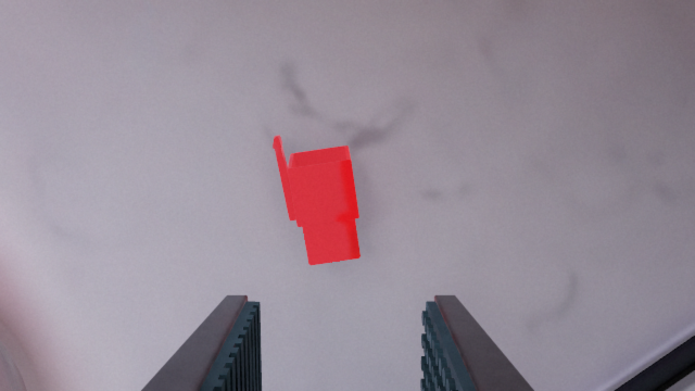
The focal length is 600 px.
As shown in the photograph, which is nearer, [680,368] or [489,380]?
[489,380]

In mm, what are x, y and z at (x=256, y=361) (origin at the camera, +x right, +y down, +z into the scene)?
(-19, 35, 128)

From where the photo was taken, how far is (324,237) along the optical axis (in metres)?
0.163

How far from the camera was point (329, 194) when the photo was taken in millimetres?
158

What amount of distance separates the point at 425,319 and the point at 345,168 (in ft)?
0.156

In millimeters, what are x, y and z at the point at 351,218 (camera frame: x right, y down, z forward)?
(1, 6, 161)

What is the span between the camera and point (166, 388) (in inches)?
3.51

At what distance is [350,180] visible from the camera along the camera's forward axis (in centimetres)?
15.7

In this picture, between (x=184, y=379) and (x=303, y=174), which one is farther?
(x=303, y=174)

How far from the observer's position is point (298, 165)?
0.567 ft

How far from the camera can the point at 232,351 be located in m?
0.105

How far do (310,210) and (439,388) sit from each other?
0.066 metres

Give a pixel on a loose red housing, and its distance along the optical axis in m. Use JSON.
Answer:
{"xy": [306, 180], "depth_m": 0.157}

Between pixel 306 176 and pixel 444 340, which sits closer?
pixel 444 340

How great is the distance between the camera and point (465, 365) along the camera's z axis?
99 millimetres

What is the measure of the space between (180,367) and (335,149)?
8.9cm

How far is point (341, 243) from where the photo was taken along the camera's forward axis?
0.164 m
